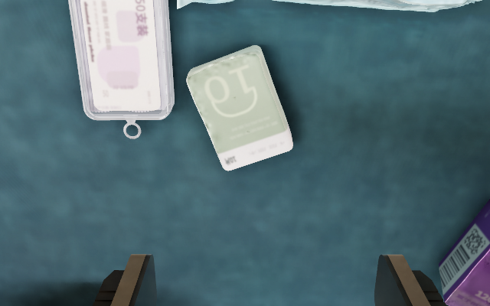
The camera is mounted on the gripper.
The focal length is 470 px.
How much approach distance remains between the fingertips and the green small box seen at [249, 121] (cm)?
16.0 centimeters.
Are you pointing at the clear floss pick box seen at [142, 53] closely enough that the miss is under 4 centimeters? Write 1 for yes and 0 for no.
0
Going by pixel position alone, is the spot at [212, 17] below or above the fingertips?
Above.
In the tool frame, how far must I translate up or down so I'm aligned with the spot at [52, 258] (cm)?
Down 12.5 centimeters.
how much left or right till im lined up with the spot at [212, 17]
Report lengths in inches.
Left 1.1 inches.
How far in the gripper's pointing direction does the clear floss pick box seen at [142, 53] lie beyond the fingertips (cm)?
16.1 centimeters.
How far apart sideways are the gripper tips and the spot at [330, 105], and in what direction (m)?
Right 0.053 meters.
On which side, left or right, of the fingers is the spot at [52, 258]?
Left.
